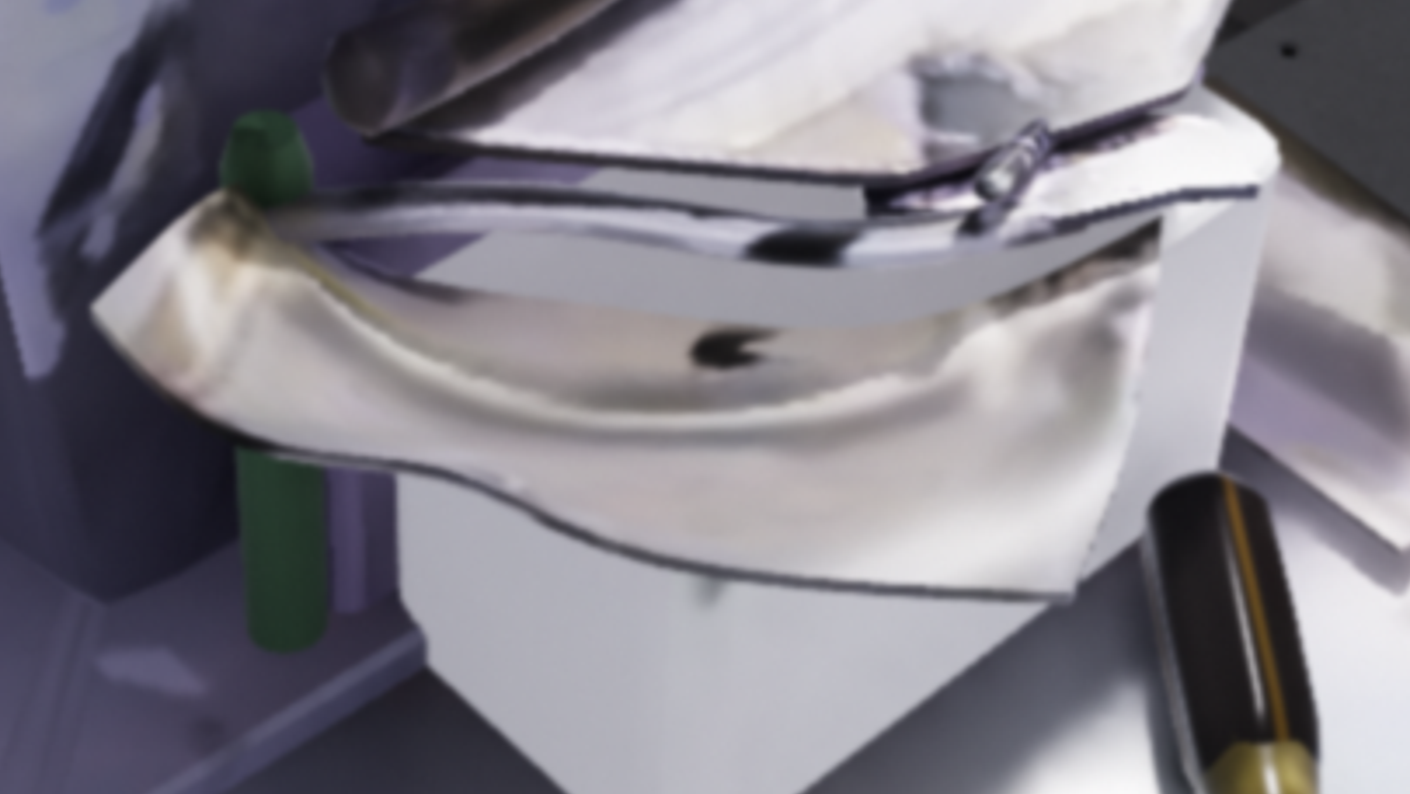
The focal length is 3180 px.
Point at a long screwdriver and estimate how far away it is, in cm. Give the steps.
Position in the image: (1237, 628)
Edge pixels: (1173, 719), (1311, 691)
Span in pixels = sqrt((1311 - 1173)^2 + (719 - 691)^2) = 141 px
True span ≈ 2.7 cm
Depth = focal length * true span / span in pixels = 3180 * 2.7 / 141 = 60.9 cm
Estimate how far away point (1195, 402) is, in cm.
64.7
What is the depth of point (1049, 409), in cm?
53.5
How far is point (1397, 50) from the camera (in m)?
1.336
